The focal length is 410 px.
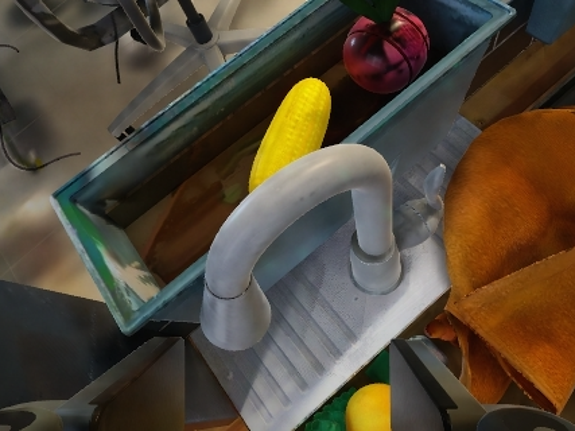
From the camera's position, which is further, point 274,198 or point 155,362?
point 274,198

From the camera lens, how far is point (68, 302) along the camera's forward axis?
239 millimetres

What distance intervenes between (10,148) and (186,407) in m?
1.375

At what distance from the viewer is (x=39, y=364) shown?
0.599 ft

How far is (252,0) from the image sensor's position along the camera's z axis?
4.390ft

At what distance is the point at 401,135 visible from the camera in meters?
0.251

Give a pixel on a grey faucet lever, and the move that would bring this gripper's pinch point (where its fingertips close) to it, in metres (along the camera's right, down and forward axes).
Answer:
(412,226), offset (0.091, -0.030, 0.200)

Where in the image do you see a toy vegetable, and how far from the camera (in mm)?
[370,50], 230 mm

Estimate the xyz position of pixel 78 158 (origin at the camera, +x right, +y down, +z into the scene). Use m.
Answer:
(-0.622, -0.171, 1.251)

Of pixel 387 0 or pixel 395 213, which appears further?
pixel 395 213

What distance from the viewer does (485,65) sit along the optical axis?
35.6cm

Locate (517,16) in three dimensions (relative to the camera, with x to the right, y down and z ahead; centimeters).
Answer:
(19.1, -16.5, 32.8)

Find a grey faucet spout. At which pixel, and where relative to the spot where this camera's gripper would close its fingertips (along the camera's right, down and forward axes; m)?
(263, 218), offset (-0.009, -0.038, 0.056)

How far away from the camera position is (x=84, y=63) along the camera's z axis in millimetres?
1403

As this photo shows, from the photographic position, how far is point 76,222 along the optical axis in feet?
0.748

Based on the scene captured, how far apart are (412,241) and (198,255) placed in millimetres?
153

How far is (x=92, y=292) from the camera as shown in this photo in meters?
1.069

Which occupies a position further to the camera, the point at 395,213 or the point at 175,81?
the point at 175,81

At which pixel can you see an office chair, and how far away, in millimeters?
[142,26], 707 millimeters

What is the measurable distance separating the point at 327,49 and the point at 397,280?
0.190m

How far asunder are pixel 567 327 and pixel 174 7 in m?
1.484
